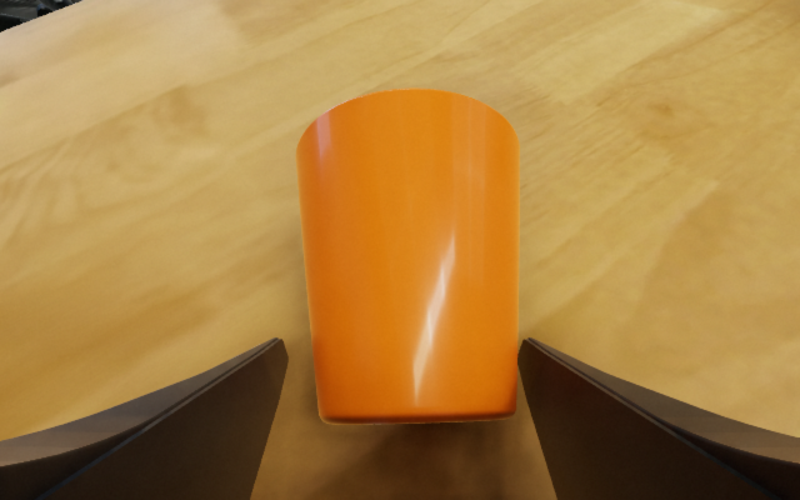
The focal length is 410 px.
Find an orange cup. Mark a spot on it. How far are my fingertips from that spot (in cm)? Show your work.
Where the fingertips would meet: at (402, 347), depth ≈ 12.8 cm
Orange cup: at (421, 159), depth ≈ 10.4 cm
Forward = object depth − fingertip depth = 10.4 − 12.8 = -2.4 cm
Right of the fingertips ≈ 0.5 cm
Down from the fingertips ≈ -5.4 cm
Straight-line distance = √(forward² + right² + down²) = √((-2.4)² + 0.5² + (-5.4)²) = 5.9 cm
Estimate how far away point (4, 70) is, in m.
0.263
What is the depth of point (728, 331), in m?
0.145
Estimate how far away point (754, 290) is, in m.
0.152
